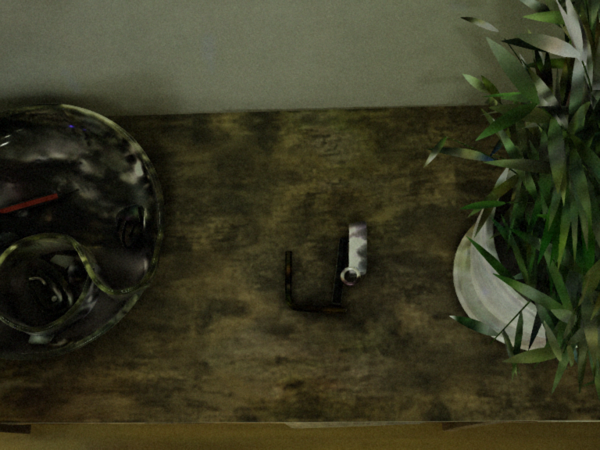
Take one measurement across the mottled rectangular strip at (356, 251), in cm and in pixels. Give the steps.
Actual size ≈ 7.1 cm
Edge pixels: (350, 285), (362, 221)
Size in pixels = √((362 - 350)² + (285 - 221)²) = 65 px
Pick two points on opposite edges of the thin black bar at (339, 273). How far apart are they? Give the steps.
Actual size ≈ 7.3 cm
Edge pixels: (336, 304), (344, 237)
Size in pixels = √((344 - 336)² + (304 - 237)²) = 67 px
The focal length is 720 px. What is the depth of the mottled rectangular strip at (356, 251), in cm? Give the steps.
Depth = focal length × actual size / size in pixels = 720 × 7.1 / 65 = 78.6 cm
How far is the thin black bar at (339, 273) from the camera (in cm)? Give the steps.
Depth = focal length × actual size / size in pixels = 720 × 7.3 / 67 = 78.4 cm
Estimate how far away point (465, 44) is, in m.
0.708
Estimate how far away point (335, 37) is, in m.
0.695
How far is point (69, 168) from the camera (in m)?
0.814
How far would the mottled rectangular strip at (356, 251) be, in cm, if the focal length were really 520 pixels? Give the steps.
Depth = focal length × actual size / size in pixels = 520 × 7.1 / 65 = 56.8 cm
